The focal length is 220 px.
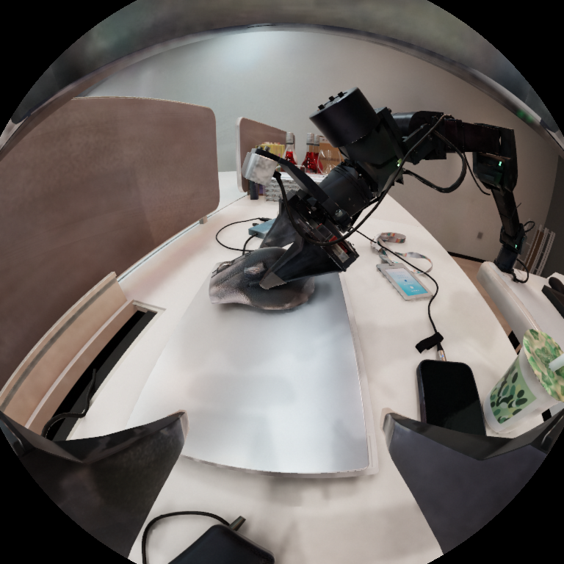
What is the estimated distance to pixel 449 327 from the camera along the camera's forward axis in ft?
0.84

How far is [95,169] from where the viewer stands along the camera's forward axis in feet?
0.73

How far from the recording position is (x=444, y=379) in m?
0.18

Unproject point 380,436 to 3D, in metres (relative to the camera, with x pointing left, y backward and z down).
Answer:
(-0.088, -0.148, 0.139)

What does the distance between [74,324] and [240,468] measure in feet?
0.91

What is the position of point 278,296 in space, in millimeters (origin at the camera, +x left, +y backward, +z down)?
(3, -231, 15)

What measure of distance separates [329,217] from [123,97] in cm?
41.6

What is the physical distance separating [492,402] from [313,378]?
20.6 cm

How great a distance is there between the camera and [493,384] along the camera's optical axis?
0.536 ft

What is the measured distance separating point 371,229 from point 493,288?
15.45 inches

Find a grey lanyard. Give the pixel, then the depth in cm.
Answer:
[380,240], 46.9 cm

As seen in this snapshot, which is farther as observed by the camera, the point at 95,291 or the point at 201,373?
the point at 95,291

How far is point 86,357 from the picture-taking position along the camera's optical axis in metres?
0.21

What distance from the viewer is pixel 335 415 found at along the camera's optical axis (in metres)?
0.13

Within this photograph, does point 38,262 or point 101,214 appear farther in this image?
point 101,214

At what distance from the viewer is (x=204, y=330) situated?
0.743 feet

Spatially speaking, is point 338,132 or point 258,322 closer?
point 338,132

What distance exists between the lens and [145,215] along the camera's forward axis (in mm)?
365
